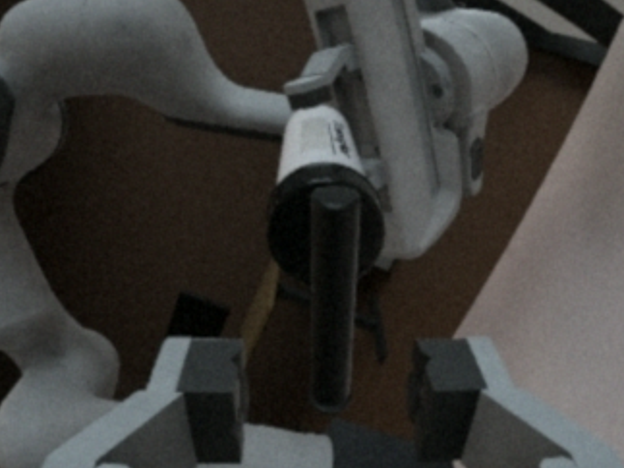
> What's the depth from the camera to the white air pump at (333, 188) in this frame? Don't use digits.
twelve centimetres
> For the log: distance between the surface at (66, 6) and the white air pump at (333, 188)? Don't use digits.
forty centimetres
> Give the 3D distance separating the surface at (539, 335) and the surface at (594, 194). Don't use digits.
thirteen centimetres
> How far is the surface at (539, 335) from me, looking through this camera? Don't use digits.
forty-one centimetres
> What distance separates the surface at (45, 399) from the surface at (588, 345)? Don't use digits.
fifty-two centimetres
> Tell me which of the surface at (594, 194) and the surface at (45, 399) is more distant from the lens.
the surface at (45, 399)
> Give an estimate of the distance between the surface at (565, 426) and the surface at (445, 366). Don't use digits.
two centimetres
